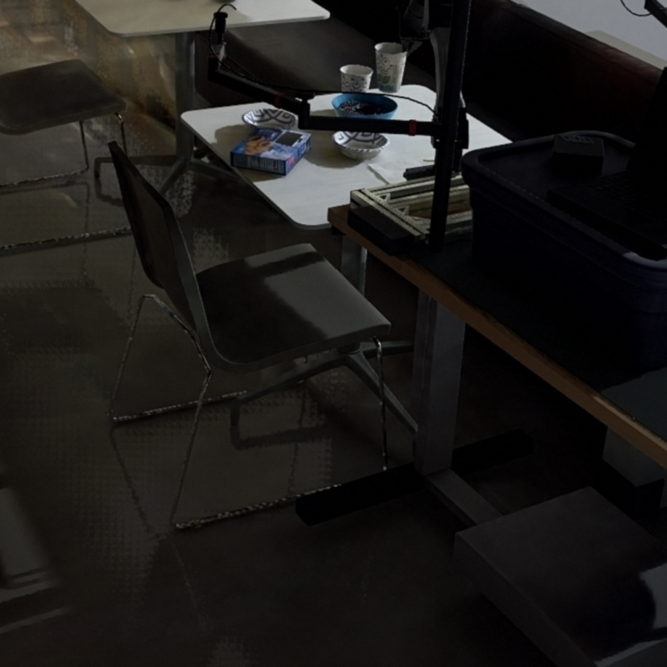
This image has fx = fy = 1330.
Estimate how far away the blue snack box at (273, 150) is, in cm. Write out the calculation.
Physical size ≈ 17.0 cm
Opposite edges: (237, 144), (303, 156)
Size in the image = √((303 − 237)² + (156 − 144)²) = 67 px
Distance = focal length × physical size ÷ size in the image = 1330 × 17.0 ÷ 67 = 337.5 cm
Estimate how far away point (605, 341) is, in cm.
239.5
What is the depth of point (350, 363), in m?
3.700
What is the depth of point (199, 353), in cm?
318.2
